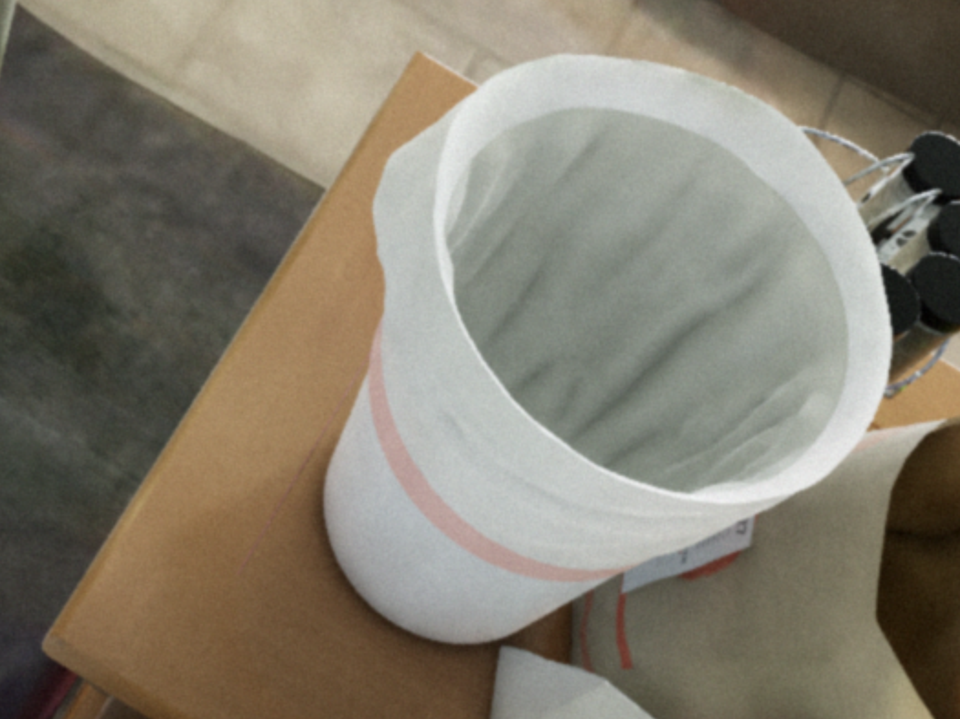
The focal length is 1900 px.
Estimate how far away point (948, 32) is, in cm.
254.8
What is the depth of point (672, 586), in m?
1.065
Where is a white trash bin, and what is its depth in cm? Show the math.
Position in the image: (604, 322)
Opposite edges: (342, 433), (844, 187)
Size in the image = √((844 - 342)² + (433 - 187)²) = 559 px
True size ≈ 30.5 cm
Depth = focal length × true size / size in the image = 1900 × 30.5 / 559 = 103.7 cm
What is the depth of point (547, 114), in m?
0.964
